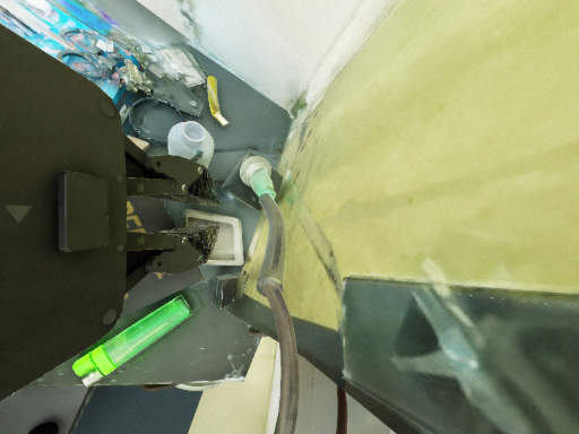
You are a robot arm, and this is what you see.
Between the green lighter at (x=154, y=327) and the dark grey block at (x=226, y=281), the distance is 7.3 centimeters.
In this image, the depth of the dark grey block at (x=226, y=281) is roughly 18.7 centimeters.
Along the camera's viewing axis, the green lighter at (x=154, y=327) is 17.7 centimeters out.
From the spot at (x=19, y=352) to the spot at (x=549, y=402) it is 10.8 centimeters.
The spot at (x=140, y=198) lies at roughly 16.8 centimeters from the camera.
